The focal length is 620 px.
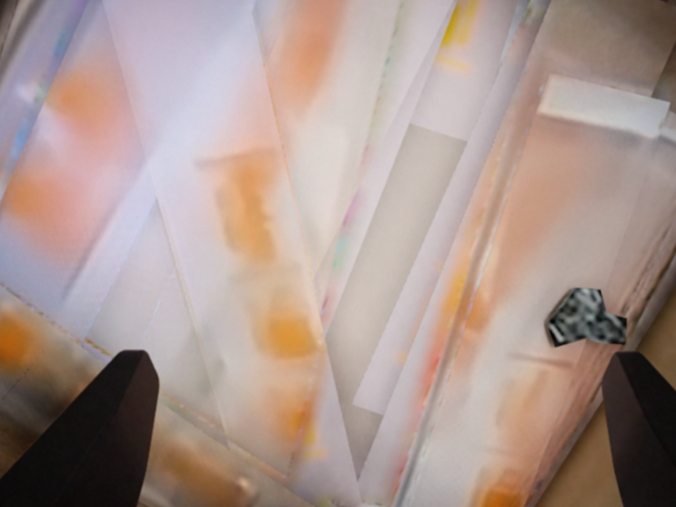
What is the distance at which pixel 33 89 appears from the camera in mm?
219

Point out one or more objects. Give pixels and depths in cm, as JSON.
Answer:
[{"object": "small crumpled scrap", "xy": [582, 312], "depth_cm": 21.4}]

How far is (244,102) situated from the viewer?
0.205 meters

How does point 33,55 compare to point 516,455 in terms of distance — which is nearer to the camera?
point 33,55

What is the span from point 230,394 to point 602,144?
0.161 metres

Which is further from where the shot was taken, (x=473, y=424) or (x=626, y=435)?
(x=473, y=424)

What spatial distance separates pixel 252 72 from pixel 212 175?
0.036 meters

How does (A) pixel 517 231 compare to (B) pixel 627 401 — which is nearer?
(B) pixel 627 401

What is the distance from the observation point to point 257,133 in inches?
8.15

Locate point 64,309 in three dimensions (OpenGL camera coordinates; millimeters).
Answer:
(-97, -20, -228)

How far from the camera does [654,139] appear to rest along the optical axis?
0.204 metres

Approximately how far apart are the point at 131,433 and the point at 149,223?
5.20 inches

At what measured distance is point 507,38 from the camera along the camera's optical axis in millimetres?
212

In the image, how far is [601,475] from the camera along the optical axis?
0.713 feet

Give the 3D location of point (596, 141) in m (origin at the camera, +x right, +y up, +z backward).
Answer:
(0.088, 0.038, -0.205)

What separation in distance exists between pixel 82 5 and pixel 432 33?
0.116 meters

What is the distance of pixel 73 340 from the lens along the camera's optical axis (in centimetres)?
23.0

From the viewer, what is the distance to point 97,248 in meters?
0.222
